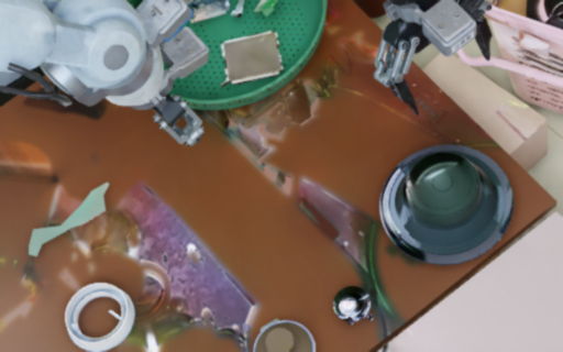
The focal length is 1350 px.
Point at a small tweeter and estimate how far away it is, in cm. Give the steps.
Pixel: (351, 307)
Endpoints: (338, 317), (365, 291)
Size in pixels = sqrt((365 - 338)**2 + (317 - 291)**2) = 37 px
Physical size ~ 4.4 cm
Depth = focal length * physical size / size in pixels = 1350 * 4.4 / 37 = 160.5 cm
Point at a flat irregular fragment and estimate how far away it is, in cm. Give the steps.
Pixel: (98, 206)
Endpoints: (28, 247), (103, 197)
Size in pixels = sqrt((103 - 28)**2 + (247 - 197)**2) = 90 px
Physical size ~ 11.0 cm
Depth = focal length * physical size / size in pixels = 1350 * 11.0 / 90 = 165.0 cm
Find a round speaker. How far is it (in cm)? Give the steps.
Pixel: (444, 216)
Endpoints: (379, 204), (513, 204)
Size in pixels = 513 - 379 = 134 px
Physical size ~ 15.6 cm
Depth = focal length * physical size / size in pixels = 1350 * 15.6 / 134 = 157.2 cm
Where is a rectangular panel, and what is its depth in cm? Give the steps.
Pixel: (245, 65)
Endpoints: (225, 63), (279, 52)
Size in pixels = sqrt((279 - 225)**2 + (63 - 52)**2) = 55 px
Physical size ~ 7.0 cm
Depth = focal length * physical size / size in pixels = 1350 * 7.0 / 55 = 171.8 cm
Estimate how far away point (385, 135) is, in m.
1.64
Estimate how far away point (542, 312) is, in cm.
149.6
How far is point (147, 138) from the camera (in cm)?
169.9
